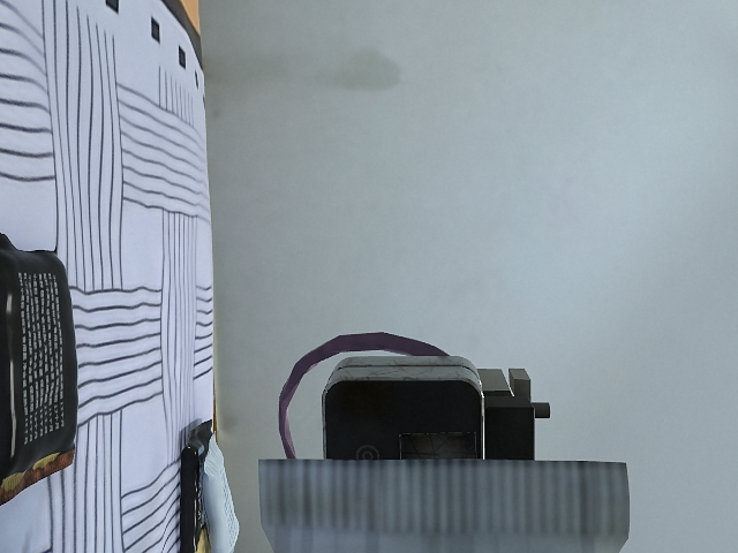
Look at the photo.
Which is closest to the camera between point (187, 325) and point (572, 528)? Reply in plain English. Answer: Point (572, 528) is the nearer one.
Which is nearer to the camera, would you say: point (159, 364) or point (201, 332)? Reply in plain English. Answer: Point (159, 364), it seems.
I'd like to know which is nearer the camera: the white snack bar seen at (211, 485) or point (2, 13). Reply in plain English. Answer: The nearer one is point (2, 13).
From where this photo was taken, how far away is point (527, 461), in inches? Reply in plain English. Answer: It's about 3.1 inches away.
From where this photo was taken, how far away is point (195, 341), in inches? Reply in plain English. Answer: That's 21.4 inches.
